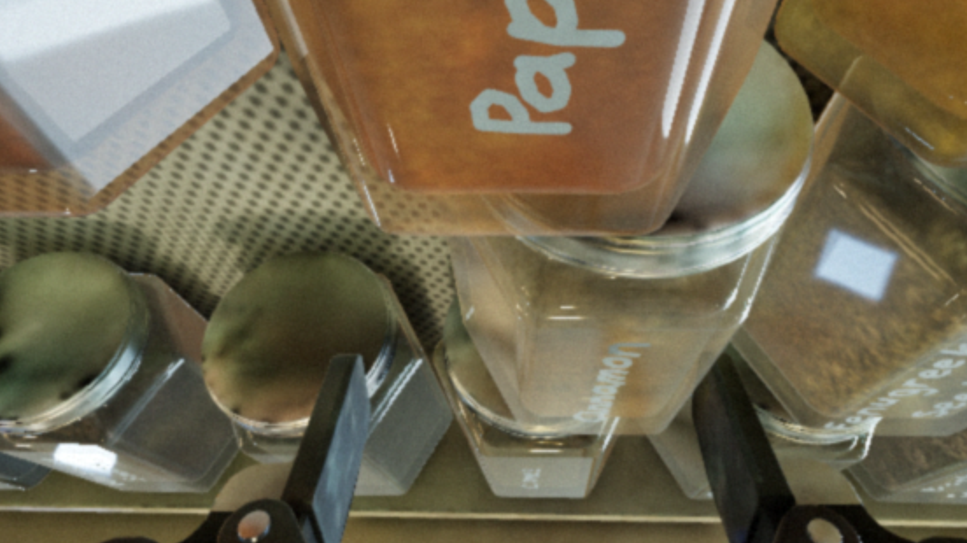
Which side would I find the point at (x=44, y=421) on relative to my fingers, left or right? Answer in a sentence.
For alignment with the point at (x=44, y=421), the direction of travel is left.
Along the approach vector, what's the offset from the TCP to the point at (x=393, y=536)? Answer in a sentence.
Along where the gripper points, the separation between its tips and the point at (x=393, y=536) is 0.039 m.
Tell me whether the point at (x=393, y=536) is left or right of the end effector. Answer in a sentence.
Compared with the jaws, the point at (x=393, y=536) is off to the left.
how far do the fingers have to go forward to get to the point at (x=44, y=421)
Answer in a sentence.
The forward distance from the fingertips along the tool axis to the point at (x=44, y=421) is 0.014 m.
